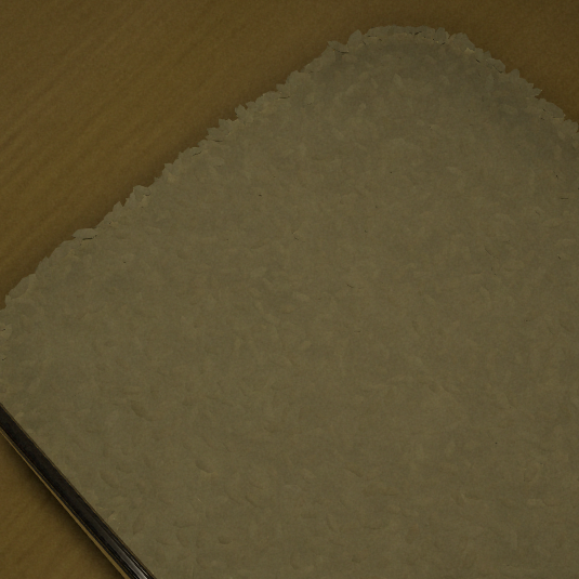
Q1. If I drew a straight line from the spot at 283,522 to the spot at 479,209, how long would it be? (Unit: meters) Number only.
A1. 0.090

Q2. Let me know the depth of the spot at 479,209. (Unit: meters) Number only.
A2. 0.270

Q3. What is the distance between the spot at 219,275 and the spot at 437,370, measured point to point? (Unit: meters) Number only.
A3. 0.055

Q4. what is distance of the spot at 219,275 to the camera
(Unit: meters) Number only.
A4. 0.260

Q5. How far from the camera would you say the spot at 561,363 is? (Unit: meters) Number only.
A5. 0.253

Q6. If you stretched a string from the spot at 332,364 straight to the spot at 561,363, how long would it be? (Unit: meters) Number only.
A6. 0.052

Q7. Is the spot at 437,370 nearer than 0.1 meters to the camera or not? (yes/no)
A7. no

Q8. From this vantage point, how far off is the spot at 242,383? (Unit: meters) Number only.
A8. 0.248

